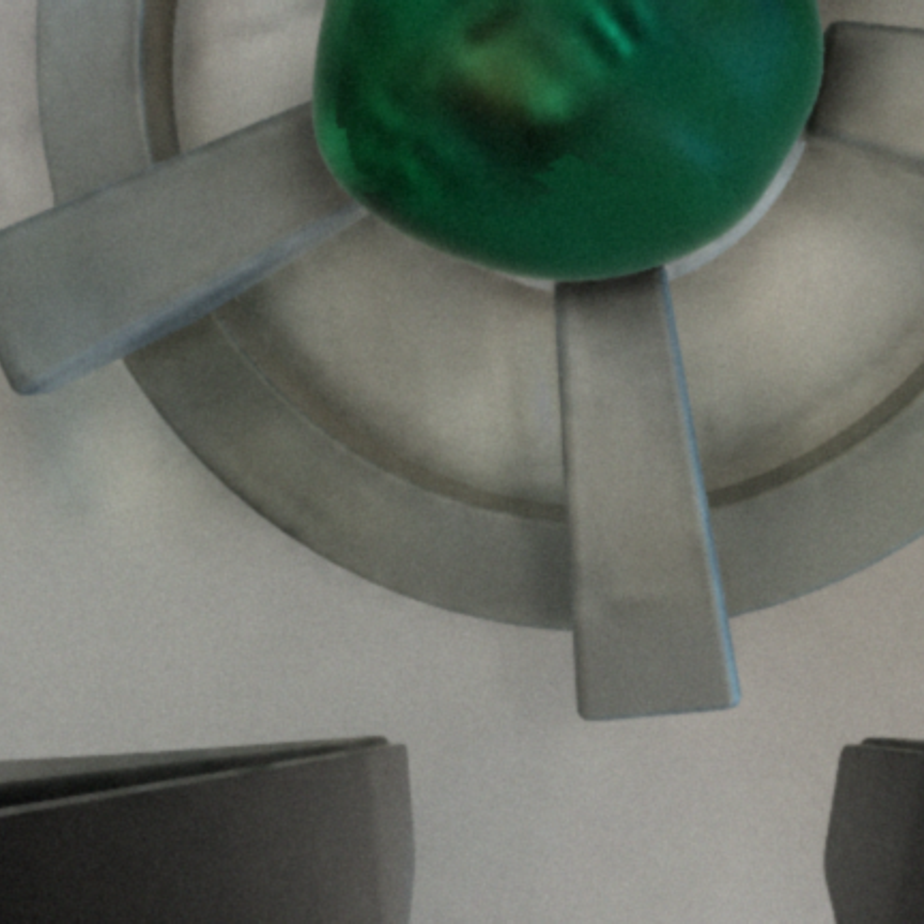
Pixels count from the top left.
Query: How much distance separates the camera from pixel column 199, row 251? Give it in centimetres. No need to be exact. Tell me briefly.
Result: Close to 13 cm.
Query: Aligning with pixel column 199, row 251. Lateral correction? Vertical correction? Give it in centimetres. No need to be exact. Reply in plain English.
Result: 4 cm left and 1 cm up to line up with pixel column 199, row 251.
